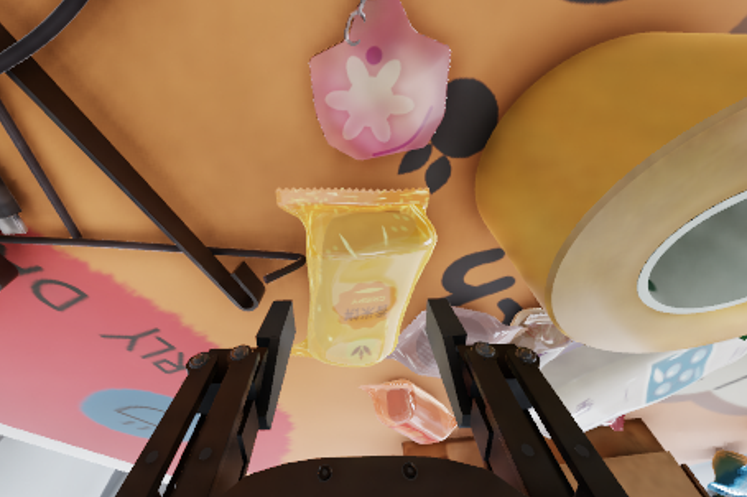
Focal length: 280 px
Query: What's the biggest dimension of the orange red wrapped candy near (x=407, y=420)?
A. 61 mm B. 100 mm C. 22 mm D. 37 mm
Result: A
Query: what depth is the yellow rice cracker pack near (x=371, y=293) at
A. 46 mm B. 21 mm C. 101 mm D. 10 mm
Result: C
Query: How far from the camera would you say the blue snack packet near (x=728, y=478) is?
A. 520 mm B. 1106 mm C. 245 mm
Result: C
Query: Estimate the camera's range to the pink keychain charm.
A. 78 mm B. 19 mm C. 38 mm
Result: A
